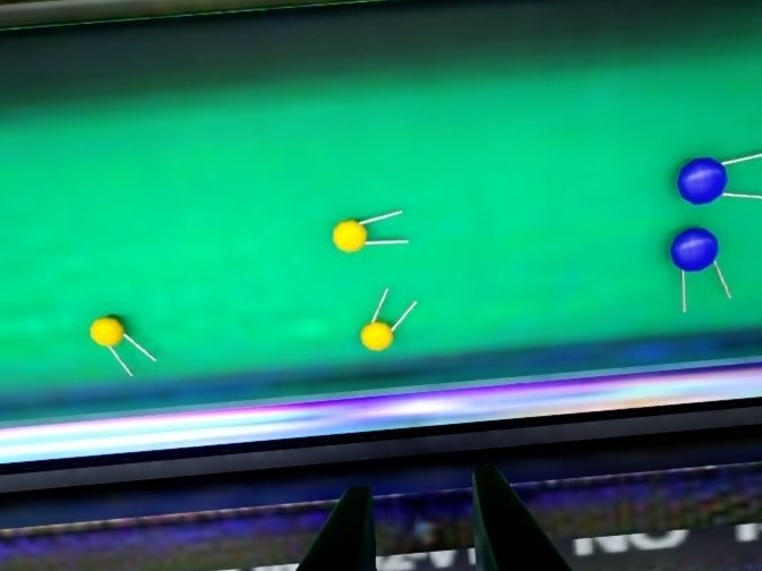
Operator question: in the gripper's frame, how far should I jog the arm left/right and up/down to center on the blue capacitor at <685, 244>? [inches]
It's 1.5 inches right and 1.2 inches up.

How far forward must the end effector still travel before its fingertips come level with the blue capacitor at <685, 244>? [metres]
Looks like 0.018 metres.

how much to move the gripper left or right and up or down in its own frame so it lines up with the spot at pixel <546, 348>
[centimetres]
Move 2.0 centimetres right and 1.1 centimetres up.

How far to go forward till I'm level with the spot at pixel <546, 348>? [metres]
About 0.022 metres along the axis.

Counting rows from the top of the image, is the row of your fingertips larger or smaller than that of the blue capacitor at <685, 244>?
The row number is larger for the fingertips.

